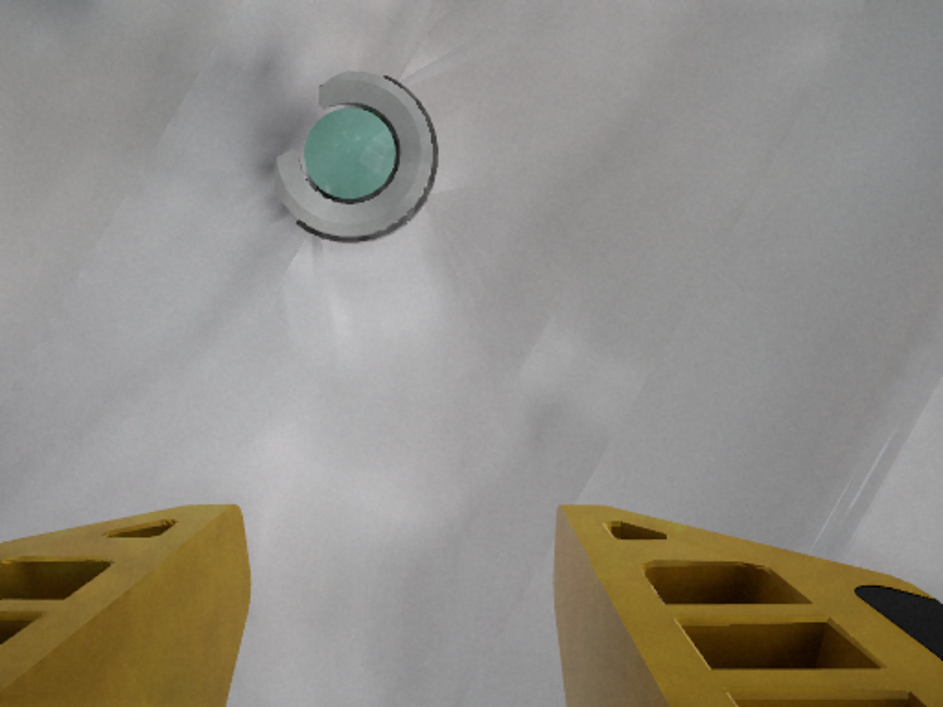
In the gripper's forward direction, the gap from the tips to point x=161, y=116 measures 21.2 cm.
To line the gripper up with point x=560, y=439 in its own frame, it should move 4.0 cm right and 9.4 cm down.
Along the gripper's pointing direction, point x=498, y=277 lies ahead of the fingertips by 21.2 cm.
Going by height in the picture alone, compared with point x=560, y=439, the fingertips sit lower.
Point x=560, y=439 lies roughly 19.9 cm from the fingertips.
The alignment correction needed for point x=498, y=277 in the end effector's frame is 1.8 cm right and 5.0 cm down.
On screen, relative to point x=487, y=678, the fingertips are higher.
